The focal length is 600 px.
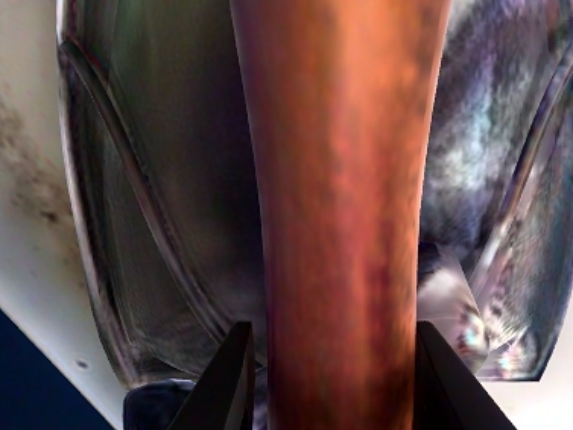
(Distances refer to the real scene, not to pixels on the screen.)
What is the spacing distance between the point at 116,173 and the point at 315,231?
0.407ft

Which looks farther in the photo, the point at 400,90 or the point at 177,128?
the point at 177,128

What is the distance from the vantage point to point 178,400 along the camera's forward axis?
6.44 inches

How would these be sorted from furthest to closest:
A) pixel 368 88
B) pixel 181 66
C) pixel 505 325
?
1. pixel 505 325
2. pixel 181 66
3. pixel 368 88

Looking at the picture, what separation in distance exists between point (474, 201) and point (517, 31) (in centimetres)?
4.9

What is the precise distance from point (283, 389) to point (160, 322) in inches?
4.56

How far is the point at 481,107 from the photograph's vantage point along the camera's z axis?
16.2cm

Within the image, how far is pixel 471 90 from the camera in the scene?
0.159 m

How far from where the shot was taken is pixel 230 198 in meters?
0.171

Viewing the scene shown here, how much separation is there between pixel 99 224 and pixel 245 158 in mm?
69

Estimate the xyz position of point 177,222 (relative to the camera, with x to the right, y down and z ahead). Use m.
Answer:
(-0.033, 0.002, 0.181)

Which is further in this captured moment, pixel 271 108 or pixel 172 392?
pixel 172 392

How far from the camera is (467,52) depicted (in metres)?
0.154

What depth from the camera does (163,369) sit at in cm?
23.8

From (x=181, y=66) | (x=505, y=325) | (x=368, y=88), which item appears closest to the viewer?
(x=368, y=88)

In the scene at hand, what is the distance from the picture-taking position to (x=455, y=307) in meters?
0.149

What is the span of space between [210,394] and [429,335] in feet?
0.129

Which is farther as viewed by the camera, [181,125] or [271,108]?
[181,125]

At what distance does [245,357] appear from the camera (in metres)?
0.099

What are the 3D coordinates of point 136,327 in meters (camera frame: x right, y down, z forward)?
(-0.054, 0.040, 0.218)

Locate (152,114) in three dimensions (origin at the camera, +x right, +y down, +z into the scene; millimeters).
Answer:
(-39, -29, 173)

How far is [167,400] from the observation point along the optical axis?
0.163 metres

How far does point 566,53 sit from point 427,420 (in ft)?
0.372
